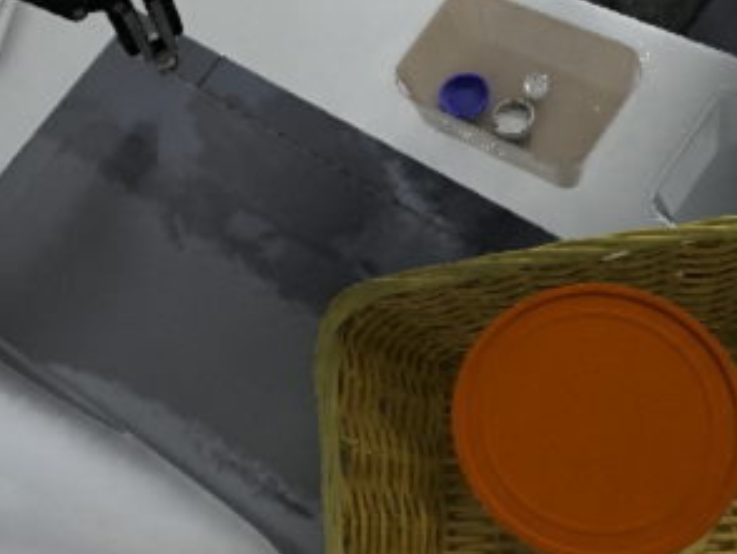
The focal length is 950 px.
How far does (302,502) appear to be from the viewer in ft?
1.353

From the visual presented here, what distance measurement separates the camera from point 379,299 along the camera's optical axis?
0.371 m

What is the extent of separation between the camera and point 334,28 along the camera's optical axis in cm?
82.4

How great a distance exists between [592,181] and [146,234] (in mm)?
362

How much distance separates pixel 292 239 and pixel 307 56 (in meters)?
0.400

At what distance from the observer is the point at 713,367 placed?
0.256 metres

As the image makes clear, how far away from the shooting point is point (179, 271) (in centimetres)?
47.1

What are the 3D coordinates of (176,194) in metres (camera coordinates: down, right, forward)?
(-0.044, -0.101, 0.489)

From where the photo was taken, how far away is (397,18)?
2.657 ft

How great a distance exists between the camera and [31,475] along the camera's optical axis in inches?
7.45

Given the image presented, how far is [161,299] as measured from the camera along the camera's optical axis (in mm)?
468

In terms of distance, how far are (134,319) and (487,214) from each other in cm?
18.1

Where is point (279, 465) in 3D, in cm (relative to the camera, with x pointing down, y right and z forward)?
(8.3, -4.0, 42.1)

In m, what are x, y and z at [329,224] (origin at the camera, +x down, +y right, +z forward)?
(-0.026, -0.020, 0.459)

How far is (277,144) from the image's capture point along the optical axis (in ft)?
1.589
